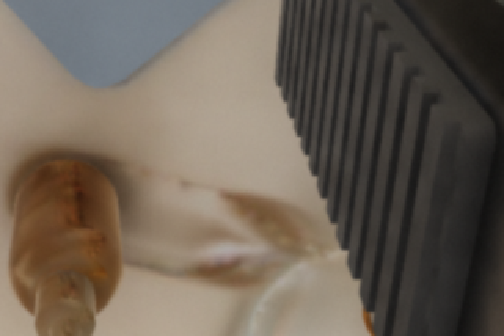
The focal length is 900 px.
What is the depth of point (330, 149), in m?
0.085
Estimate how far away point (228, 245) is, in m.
0.221
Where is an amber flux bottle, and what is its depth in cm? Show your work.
Position in the image: (71, 204)
Opposite edges: (10, 237), (120, 237)
Size in pixels = 120 - 10 = 110 px
True size ~ 2.3 cm
Depth = focal length * true size / size in pixels = 900 * 2.3 / 110 = 18.8 cm
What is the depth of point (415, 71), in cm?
6.3
